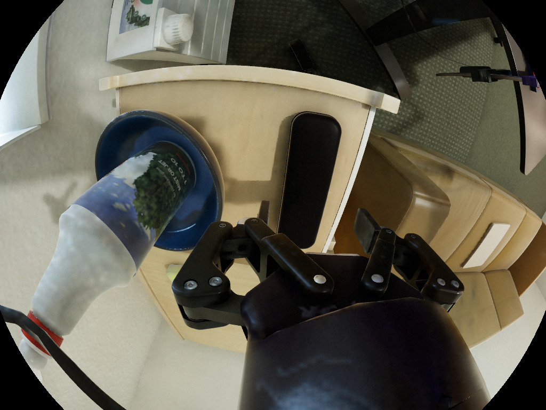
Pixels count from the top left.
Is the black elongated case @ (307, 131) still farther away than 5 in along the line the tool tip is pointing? No.
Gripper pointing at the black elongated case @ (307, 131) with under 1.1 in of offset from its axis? No.
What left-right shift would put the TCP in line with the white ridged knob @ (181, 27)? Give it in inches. 7.7 in to the left, roughly.
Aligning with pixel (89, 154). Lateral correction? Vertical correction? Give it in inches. 15.8 in to the left and 2.2 in up, roughly.
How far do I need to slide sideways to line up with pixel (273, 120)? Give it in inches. From here, 1.5 in to the left.
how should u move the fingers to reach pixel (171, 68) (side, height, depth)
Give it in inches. 6.2 in to the left, 5.9 in up and 2.5 in forward to get there.
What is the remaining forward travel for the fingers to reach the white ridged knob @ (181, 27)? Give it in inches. I'd say 6.1 in.
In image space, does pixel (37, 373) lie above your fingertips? No.
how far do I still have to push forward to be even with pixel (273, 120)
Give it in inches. Pixel (273, 120) is 3.1 in ahead.
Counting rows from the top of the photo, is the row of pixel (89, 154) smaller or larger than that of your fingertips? The row number is smaller for pixel (89, 154).
